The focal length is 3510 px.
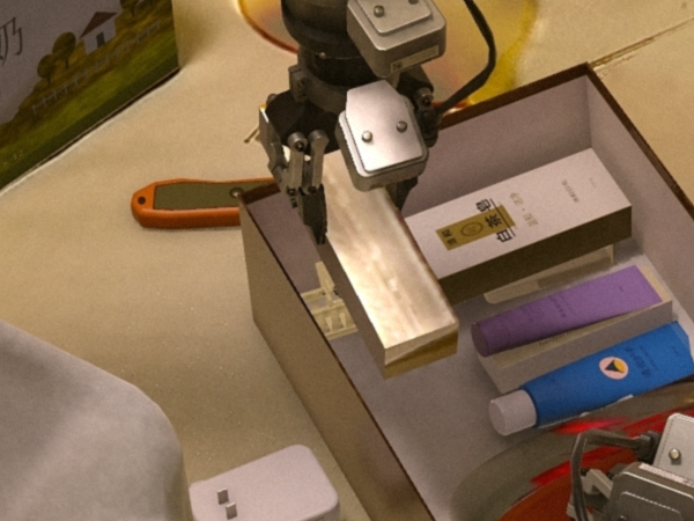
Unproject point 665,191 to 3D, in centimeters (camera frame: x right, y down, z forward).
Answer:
(19.5, -4.2, 215.4)

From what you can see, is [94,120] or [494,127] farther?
[94,120]

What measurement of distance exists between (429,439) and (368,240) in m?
0.182

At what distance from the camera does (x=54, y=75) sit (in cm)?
230.0

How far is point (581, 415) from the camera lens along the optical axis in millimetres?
2142

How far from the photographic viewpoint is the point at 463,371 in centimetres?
219.3

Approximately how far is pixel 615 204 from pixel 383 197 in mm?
218

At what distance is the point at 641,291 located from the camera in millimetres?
2192

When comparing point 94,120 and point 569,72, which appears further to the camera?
point 94,120

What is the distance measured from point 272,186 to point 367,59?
334mm

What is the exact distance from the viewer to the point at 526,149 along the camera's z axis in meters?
2.237

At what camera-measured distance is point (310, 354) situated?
83.25 inches

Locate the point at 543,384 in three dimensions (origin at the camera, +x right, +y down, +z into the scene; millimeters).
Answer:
(120, 76, 2144)

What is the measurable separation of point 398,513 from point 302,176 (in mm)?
209

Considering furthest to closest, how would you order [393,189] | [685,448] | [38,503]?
[393,189] > [685,448] > [38,503]

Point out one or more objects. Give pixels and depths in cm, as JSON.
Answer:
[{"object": "purple cream tube", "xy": [488, 331], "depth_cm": 215.0}]

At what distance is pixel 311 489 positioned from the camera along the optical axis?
2.104 meters

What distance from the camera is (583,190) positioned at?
2.215m
